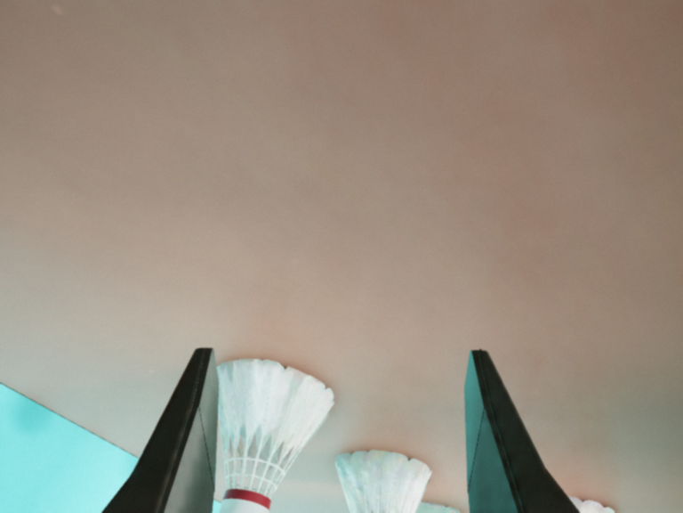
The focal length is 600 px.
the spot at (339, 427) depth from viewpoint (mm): 328
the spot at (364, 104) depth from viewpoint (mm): 158
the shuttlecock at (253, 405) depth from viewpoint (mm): 275
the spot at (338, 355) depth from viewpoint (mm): 265
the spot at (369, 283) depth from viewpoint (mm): 220
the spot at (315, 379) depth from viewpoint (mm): 286
